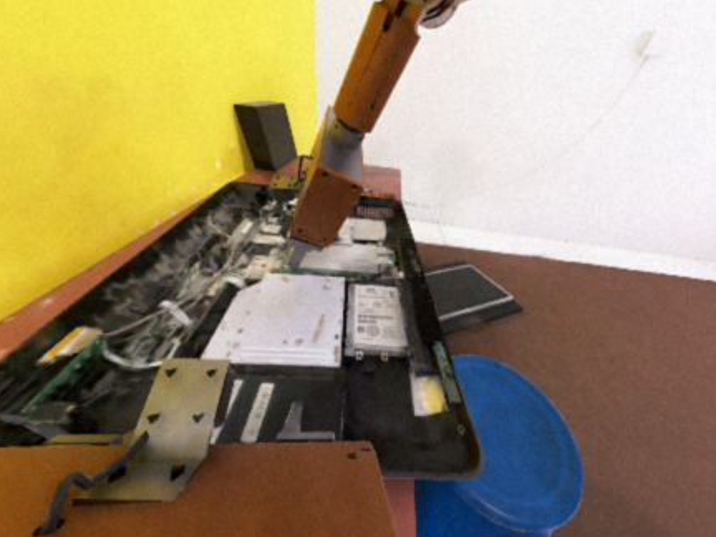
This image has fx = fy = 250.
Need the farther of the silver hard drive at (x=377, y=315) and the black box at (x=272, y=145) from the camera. the black box
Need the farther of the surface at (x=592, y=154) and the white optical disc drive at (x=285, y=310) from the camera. the surface at (x=592, y=154)
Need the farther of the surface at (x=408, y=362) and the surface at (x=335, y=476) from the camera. the surface at (x=408, y=362)
